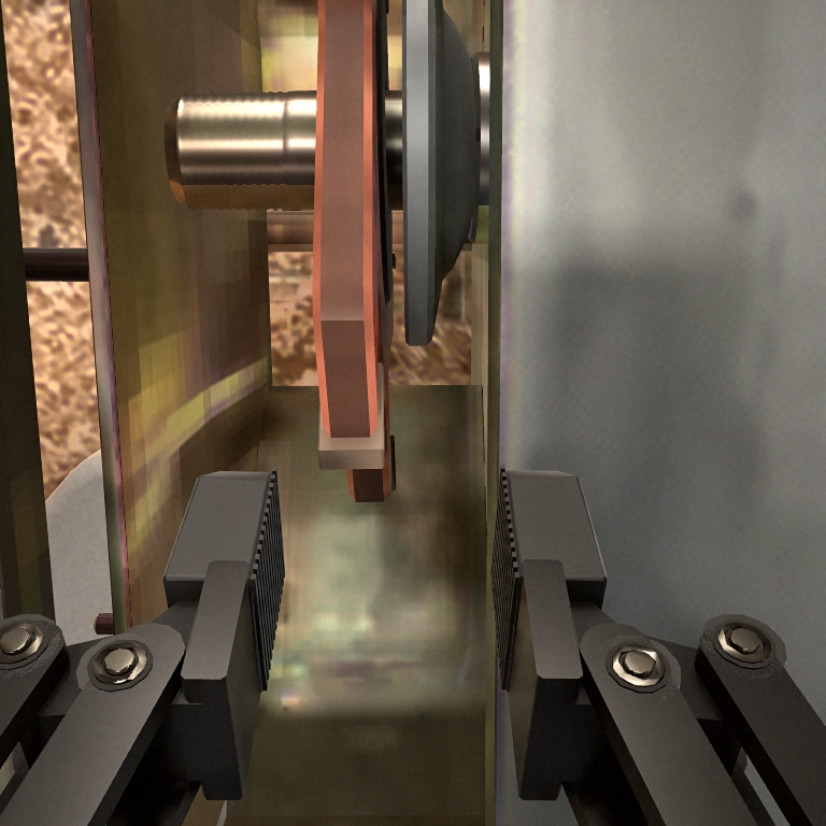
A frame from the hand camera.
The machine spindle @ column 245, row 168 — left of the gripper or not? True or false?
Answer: True
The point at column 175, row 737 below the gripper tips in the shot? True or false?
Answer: True
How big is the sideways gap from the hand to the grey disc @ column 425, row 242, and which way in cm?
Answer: 0.5 centimeters to the right
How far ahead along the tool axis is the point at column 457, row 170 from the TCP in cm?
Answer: 8.9 centimeters
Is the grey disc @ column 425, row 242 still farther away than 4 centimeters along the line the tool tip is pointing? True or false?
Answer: True
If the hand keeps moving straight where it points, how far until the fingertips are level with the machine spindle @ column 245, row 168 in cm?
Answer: 10.1 centimeters
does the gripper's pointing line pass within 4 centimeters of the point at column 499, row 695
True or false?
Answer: False
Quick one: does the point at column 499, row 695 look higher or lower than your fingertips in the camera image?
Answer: Lower
